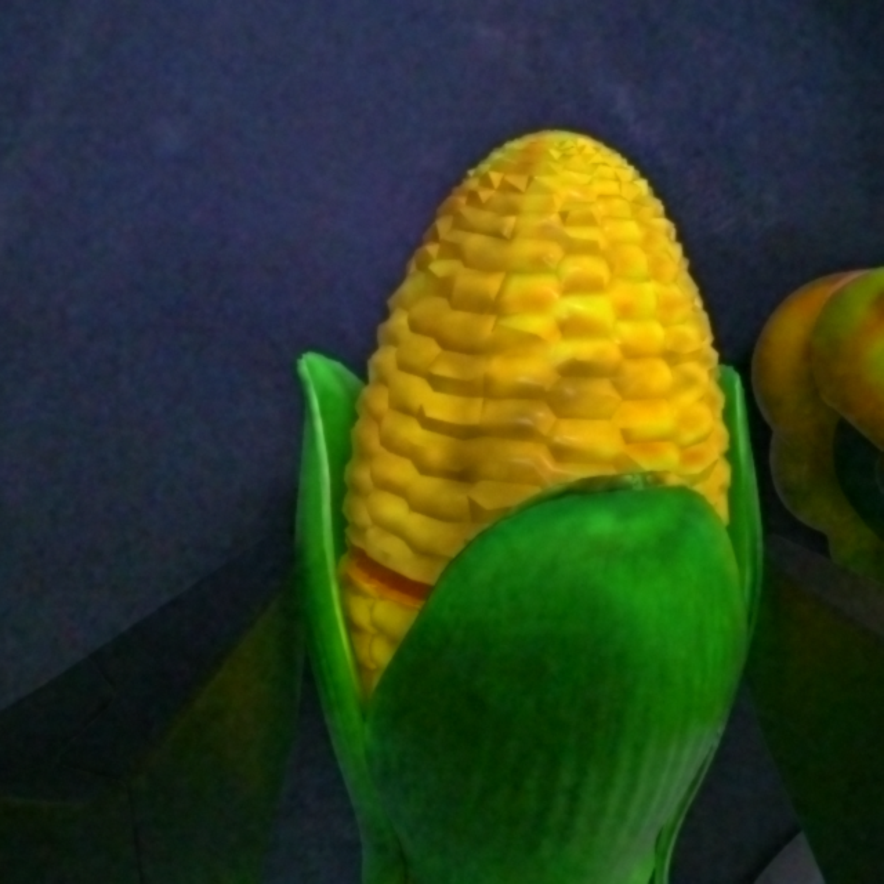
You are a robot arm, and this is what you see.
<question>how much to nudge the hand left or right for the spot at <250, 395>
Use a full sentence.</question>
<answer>In the left-right direction, the spot at <250, 395> is displaced from the claw by 33 mm to the left.</answer>
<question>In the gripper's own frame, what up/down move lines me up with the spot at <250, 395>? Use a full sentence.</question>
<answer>The up/down offset of the spot at <250, 395> from the tool axis, in gripper coordinates, is 11 mm up.</answer>
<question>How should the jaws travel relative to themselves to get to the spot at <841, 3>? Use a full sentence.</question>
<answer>In the tool frame, the spot at <841, 3> is offset from the fingertips by 52 mm to the right, 61 mm up and 58 mm forward.</answer>
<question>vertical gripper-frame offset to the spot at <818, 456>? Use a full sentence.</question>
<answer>Seen from the wrist camera, the spot at <818, 456> sits off the gripper axis vertically, at 4 mm up.</answer>
